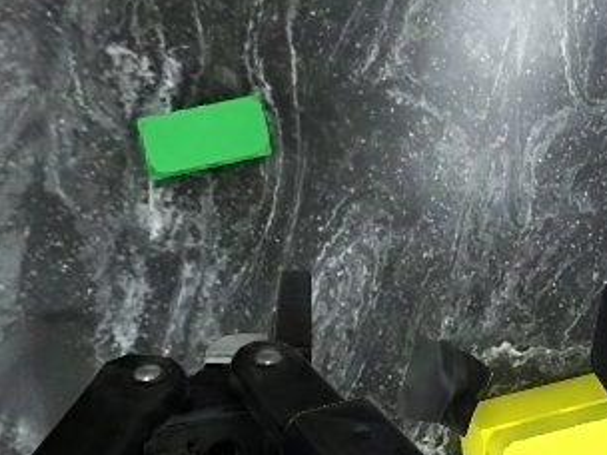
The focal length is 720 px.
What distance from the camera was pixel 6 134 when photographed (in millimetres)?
371

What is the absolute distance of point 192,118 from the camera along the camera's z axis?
347 mm

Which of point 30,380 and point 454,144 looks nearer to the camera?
point 30,380

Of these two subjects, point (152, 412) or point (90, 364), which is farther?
point (90, 364)

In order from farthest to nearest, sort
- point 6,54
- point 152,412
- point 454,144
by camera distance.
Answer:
point 454,144
point 6,54
point 152,412

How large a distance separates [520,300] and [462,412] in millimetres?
75

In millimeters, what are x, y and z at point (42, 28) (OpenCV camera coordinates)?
(-133, -101, 369)

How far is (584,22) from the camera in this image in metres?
0.42

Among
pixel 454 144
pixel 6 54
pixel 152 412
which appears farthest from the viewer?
pixel 454 144

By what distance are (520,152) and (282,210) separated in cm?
14.3

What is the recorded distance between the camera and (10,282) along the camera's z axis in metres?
0.38

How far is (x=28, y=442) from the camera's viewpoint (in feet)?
1.26

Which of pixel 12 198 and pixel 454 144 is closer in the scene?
pixel 12 198

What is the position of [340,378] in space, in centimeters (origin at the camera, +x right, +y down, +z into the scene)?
(2.1, 8.6, 40.9)

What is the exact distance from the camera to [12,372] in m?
0.38

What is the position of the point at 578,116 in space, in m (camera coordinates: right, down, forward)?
(0.162, -0.065, 0.420)

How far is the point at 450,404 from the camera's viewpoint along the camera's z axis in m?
0.42

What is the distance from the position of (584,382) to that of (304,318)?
1.122 ft

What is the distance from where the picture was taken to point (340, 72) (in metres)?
0.40

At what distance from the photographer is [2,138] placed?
0.37 metres

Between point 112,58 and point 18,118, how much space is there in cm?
5.7

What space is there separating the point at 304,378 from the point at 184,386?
1.8cm

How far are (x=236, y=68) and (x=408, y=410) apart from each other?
217 mm
